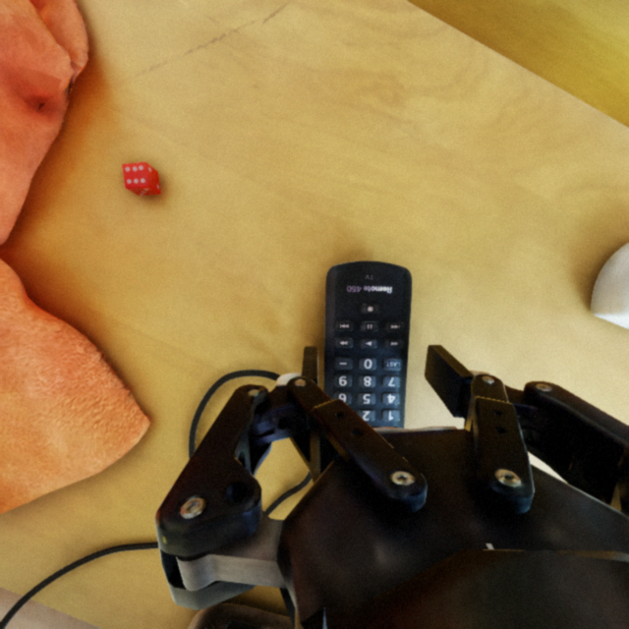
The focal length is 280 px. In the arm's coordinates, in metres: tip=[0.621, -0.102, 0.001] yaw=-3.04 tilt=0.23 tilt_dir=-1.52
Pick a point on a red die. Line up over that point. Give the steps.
Red die: at (135, 174)
Spot straight below the gripper: (367, 355)
Offset right in the image ≈ -0.139 m
Offset up in the image ≈ 0.110 m
Image right, in the arm's axes = (cos(yaw), sin(yaw)) = (cos(-3.04), sin(-3.04)) = (-0.995, -0.101)
Image up, in the arm's axes = (-sin(yaw), cos(yaw)) = (0.101, -0.995)
Move = offset right * image right + offset up * image up = -0.139 * (-0.995, -0.101) + 0.110 * (0.101, -0.995) = (0.149, -0.095) m
Goal = tip + move = (0.621, -0.102) + (0.149, -0.095) = (0.770, -0.197) m
Distance to move = sqrt(0.149^2 + (-0.095)^2) = 0.177 m
Lined up already (within 0.02 m)? 0.177 >= 0.02, so no
